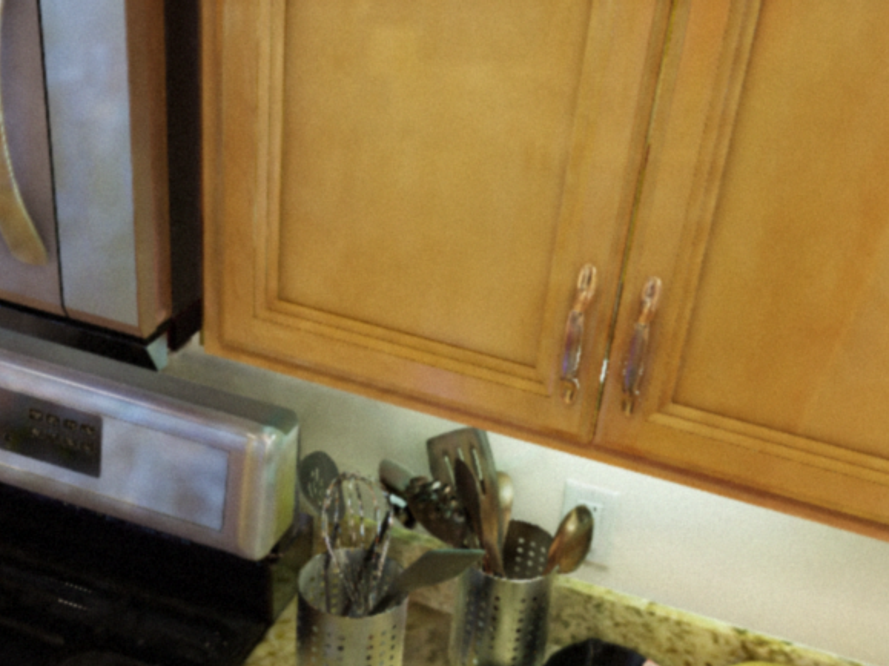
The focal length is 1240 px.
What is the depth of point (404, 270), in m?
1.05
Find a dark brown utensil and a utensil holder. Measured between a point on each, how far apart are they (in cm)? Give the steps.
Dark brown utensil: at (464, 478), depth: about 140.4 cm
Utensil holder: at (467, 656), depth: about 149.4 cm
Offset across the image: about 21.7 cm
Depth offset = 149.4 - 140.4 = 9.0 cm
Straight-line distance = sqrt(offset across the image^2 + depth offset^2) = sqrt(21.7^2 + 9.0^2) = 23.5 cm
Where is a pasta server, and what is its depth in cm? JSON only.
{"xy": [419, 494], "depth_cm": 141.1}
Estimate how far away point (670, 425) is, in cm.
103.8
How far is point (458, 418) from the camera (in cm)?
112.1
